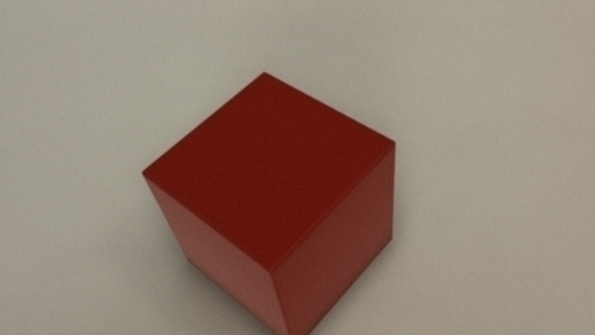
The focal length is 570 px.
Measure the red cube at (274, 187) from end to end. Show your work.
Physical span ≈ 6.4 cm
Opposite edges: (201, 123), (367, 267)
Apparent span = √((367 − 201)² + (267 − 123)²) = 220 px
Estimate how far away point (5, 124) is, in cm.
23.3
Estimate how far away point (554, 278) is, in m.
0.166
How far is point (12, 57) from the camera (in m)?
0.261
